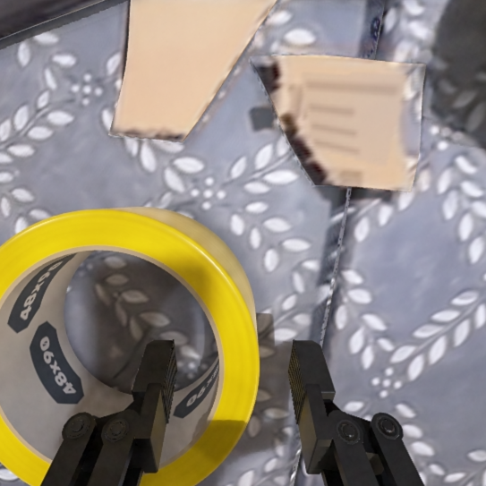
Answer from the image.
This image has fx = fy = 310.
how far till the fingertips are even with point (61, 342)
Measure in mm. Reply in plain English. Along the gripper's pointing direction, point (61, 342) lies ahead of the fingertips by 31 millimeters.
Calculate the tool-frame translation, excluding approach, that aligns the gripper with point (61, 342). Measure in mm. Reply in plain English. The alignment correction needed for point (61, 342) in the gripper's frame is 82 millimeters left and 31 millimeters down.
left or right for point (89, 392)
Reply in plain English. To grasp point (89, 392), the jaws have to slide left.
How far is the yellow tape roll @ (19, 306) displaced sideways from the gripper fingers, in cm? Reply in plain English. Measured left/right from the fingertips, the yellow tape roll @ (19, 306) sits 8.0 centimeters left.
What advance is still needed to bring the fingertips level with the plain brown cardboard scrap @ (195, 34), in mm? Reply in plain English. The approach depth from the fingertips to the plain brown cardboard scrap @ (195, 34) is about 91 millimeters.
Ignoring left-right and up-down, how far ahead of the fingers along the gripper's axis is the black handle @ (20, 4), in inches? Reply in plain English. The black handle @ (20, 4) lies ahead of the gripper tips, along the gripper axis, by 3.6 inches.
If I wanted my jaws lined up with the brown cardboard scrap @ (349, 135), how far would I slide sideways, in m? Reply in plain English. The horizontal offset in the image from the tool tip to the brown cardboard scrap @ (349, 135) is 0.052 meters right.
